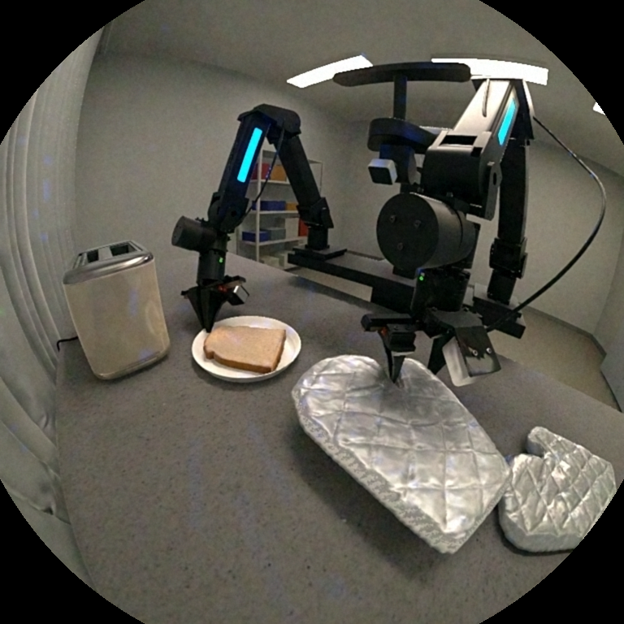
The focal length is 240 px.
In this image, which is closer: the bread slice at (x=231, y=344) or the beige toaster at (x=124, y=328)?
the beige toaster
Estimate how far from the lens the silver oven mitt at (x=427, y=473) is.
6 in
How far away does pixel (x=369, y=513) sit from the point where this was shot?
7 in
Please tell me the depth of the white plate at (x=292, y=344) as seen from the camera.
17 in
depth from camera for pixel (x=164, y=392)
12 in
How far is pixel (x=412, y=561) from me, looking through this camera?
5 in
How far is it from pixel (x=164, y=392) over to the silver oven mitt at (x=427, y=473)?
14 in
